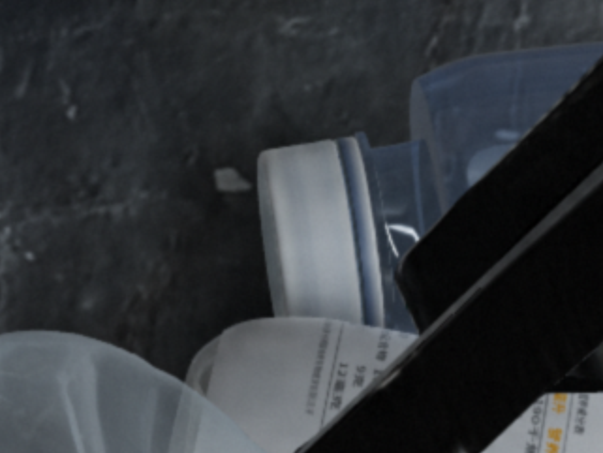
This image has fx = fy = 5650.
**Question:** Could you estimate how far the spot at pixel x=181, y=42 is from the camera?
**Answer:** about 915 mm

**Question:** Could you estimate how far the spot at pixel x=568, y=168 is from the camera?
**Answer:** about 556 mm

**Question:** Could you estimate how far the spot at pixel x=153, y=215 is from the camera?
**Answer:** about 903 mm

**Question:** Could you estimate how far the spot at pixel x=64, y=297 is from the camera?
**Answer:** about 897 mm

**Question:** Could you estimate how far the spot at pixel x=314, y=297 is from the camera?
**Answer:** about 858 mm

